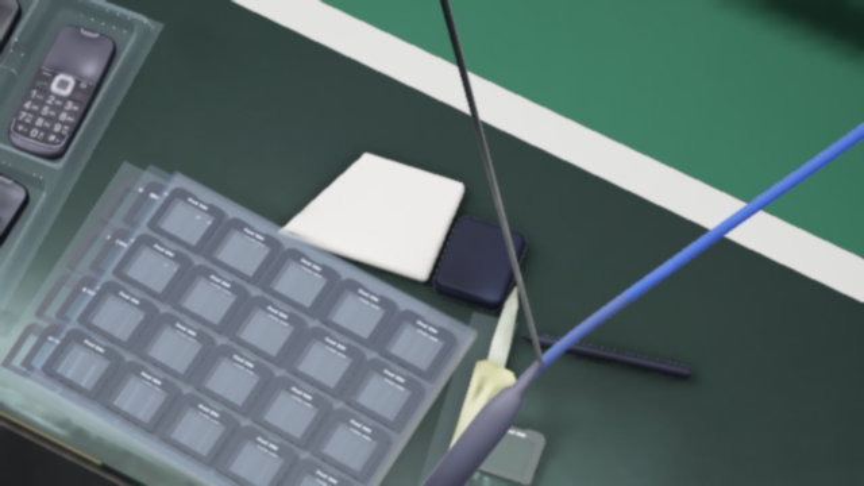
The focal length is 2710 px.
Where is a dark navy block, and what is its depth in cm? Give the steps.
Position in the image: (478, 267)
Edges: (465, 303), (492, 222)
Apparent size = √((492 − 465)² + (303 − 222)²) = 85 px
Physical size ≈ 7.0 cm
Distance from the camera = focal length × physical size ÷ apparent size = 2710 × 7.0 ÷ 85 = 223.2 cm
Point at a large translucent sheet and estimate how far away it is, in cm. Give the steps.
Position in the image: (223, 319)
Edges: (101, 269), (402, 439)
Apparent size = √((402 − 101)² + (439 − 269)²) = 346 px
Physical size ≈ 28.2 cm
Distance from the camera = focal length × physical size ÷ apparent size = 2710 × 28.2 ÷ 346 = 220.9 cm
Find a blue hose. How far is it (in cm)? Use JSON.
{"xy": [617, 305], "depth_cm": 189.3}
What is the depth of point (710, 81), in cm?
224.0
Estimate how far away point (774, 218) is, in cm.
218.0
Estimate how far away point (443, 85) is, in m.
2.246
